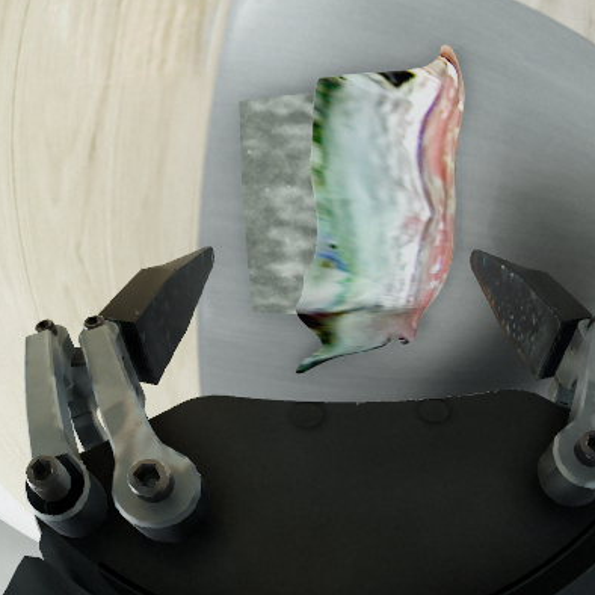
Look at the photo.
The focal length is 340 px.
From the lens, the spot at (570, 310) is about 6.8 cm away.
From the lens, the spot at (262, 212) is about 14.5 cm away.
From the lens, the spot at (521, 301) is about 8.4 cm away.
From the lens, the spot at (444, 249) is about 14.9 cm away.
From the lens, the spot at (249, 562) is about 3.0 cm away.
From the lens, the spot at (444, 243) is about 14.7 cm away.
